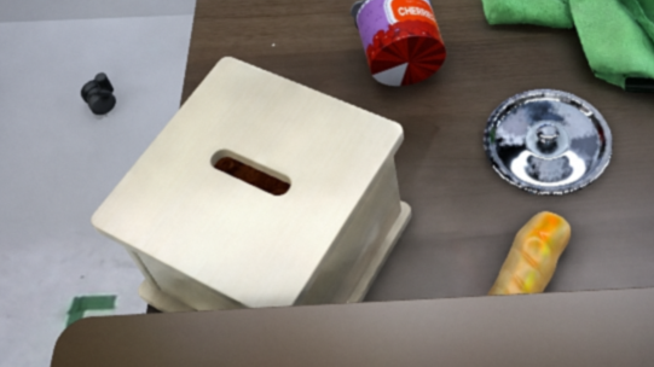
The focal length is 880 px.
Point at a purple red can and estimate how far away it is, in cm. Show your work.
Pixel: (401, 47)
Opposite edges: (364, 48), (437, 24)
Size in pixels = √((437 − 364)² + (48 − 24)²) = 77 px
Physical size ≈ 6.2 cm
Distance = focal length × physical size ÷ size in pixels = 880 × 6.2 ÷ 77 = 70.9 cm
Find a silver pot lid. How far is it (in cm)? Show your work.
Pixel: (567, 147)
Opposite edges: (483, 142), (612, 142)
Size in pixels = 612 − 483 = 129 px
Physical size ≈ 9.8 cm
Distance = focal length × physical size ÷ size in pixels = 880 × 9.8 ÷ 129 = 66.9 cm
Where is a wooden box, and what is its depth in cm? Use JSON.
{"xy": [333, 179], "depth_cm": 55.2}
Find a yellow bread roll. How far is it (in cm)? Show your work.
Pixel: (525, 257)
Opposite edges: (510, 249), (554, 270)
Size in pixels = √((554 − 510)² + (270 − 249)²) = 49 px
Physical size ≈ 3.3 cm
Distance = focal length × physical size ÷ size in pixels = 880 × 3.3 ÷ 49 = 59.3 cm
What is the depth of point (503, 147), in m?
0.68
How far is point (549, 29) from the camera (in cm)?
75.4
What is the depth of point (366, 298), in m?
0.62
